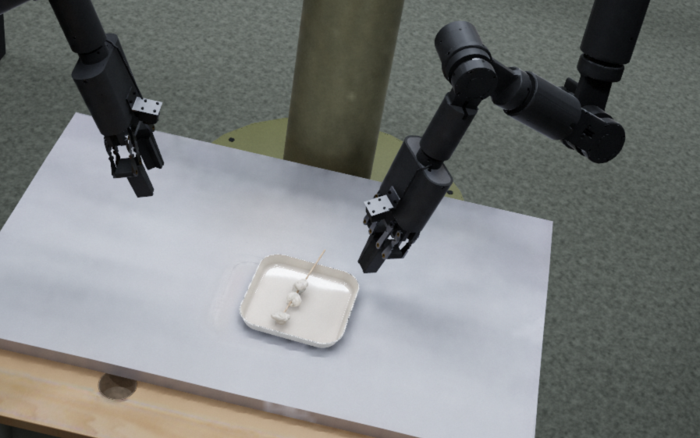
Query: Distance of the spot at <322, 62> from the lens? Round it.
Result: Roughly 184 cm
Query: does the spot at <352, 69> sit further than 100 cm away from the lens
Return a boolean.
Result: True
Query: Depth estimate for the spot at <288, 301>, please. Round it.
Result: Roughly 168 cm
